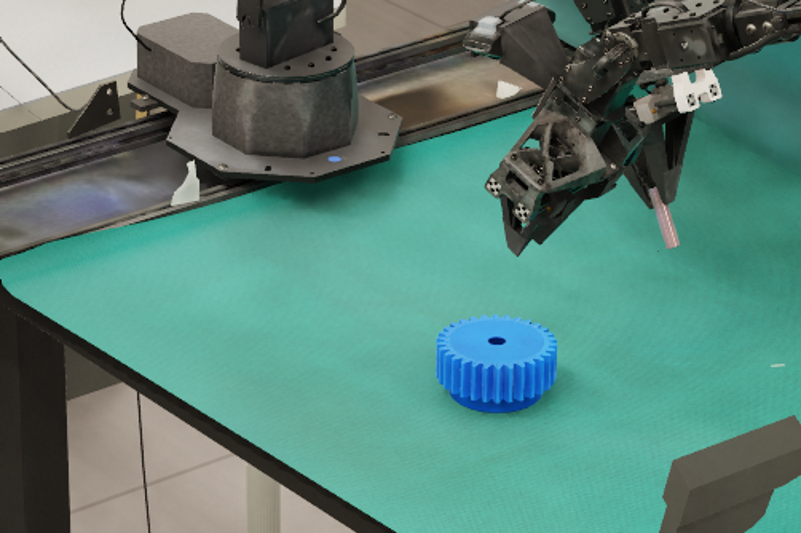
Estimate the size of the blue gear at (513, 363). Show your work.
Actual size ≈ 9.7 cm
Edges: (436, 363), (556, 363)
Apparent size = 556 - 436 = 120 px
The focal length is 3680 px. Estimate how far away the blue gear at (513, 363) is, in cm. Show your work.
Distance from the camera = focal length * actual size / apparent size = 3680 * 9.7 / 120 = 297.5 cm
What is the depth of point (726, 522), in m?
2.45
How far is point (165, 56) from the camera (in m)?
3.40
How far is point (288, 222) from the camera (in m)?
3.27
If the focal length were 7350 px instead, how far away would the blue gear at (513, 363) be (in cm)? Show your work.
Distance from the camera = focal length * actual size / apparent size = 7350 * 9.7 / 120 = 594.1 cm
